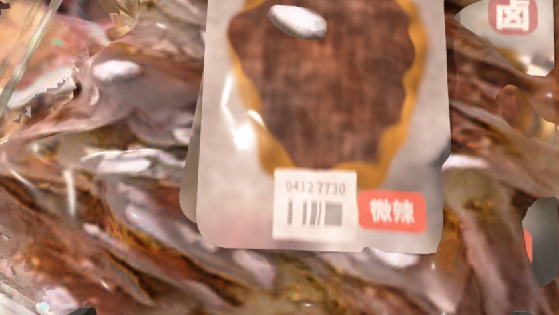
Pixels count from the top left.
Quick one: the surface at (524, 79) or the snack packet at (266, 175), which is farther out from the camera? Answer: The surface at (524, 79) is farther.
Determine the distance from the snack packet at (266, 175) to the surface at (373, 130). (in metres) Answer: Just about 0.035 metres.
please estimate depth for the surface at (296, 295)
(in metres) Answer: Maybe 0.198 metres.
